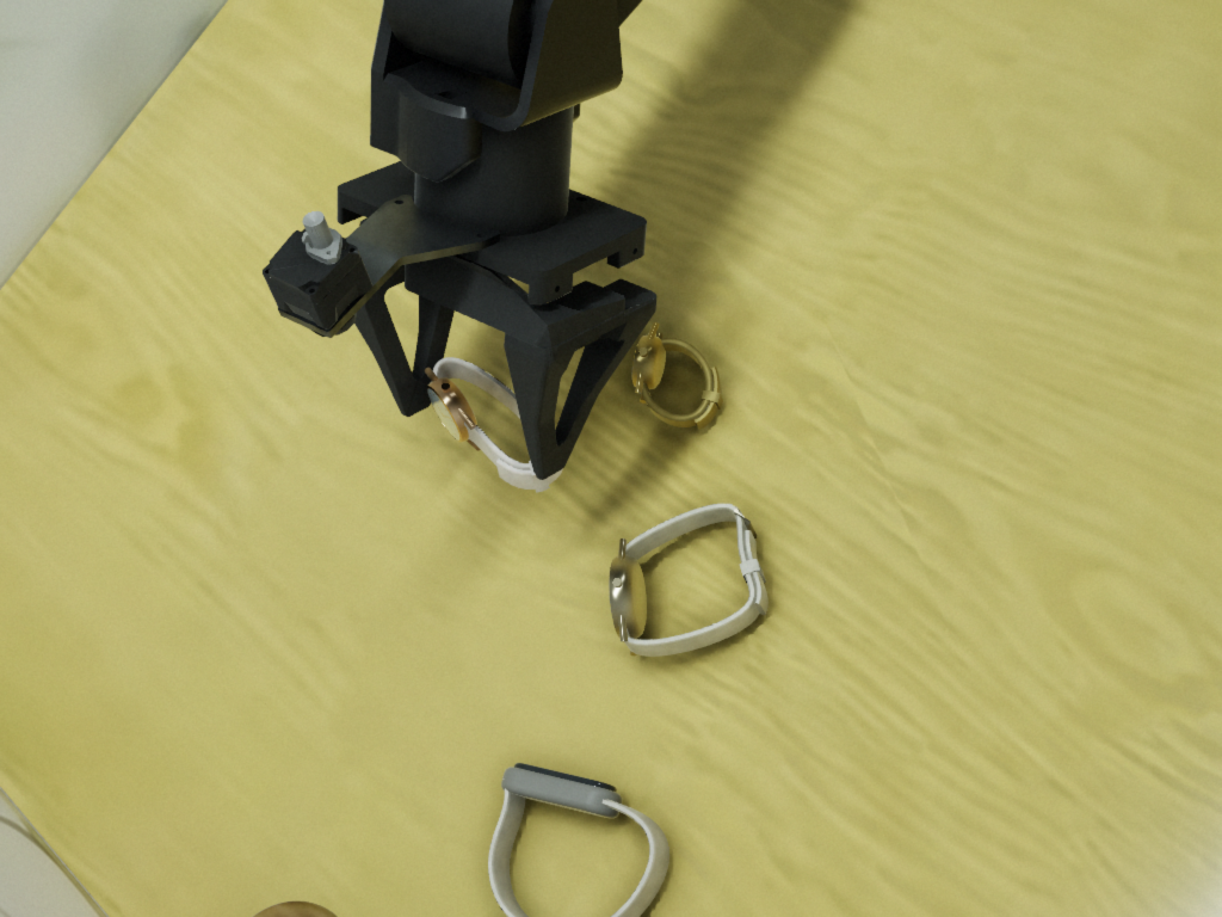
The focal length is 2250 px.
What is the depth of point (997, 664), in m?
0.823
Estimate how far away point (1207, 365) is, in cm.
82.9
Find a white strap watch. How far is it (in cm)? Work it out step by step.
Pixel: (625, 566)
Edges: (611, 607), (757, 558)
Apparent span = sqrt((757 - 611)^2 + (607 - 558)^2) = 154 px
Real span: about 5.9 cm
Distance = focal length * real span / apparent span = 2250 * 5.9 / 154 = 86.2 cm
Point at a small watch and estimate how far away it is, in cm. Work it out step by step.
Pixel: (649, 352)
Edges: (636, 351), (716, 413)
Apparent span = sqrt((716 - 636)^2 + (413 - 351)^2) = 101 px
Real span: about 4.1 cm
Distance = focal length * real span / apparent span = 2250 * 4.1 / 101 = 91.3 cm
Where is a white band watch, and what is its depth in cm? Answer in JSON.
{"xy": [455, 416], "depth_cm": 87.5}
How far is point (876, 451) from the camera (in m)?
0.870
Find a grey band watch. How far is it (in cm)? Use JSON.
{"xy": [530, 781], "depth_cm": 86.0}
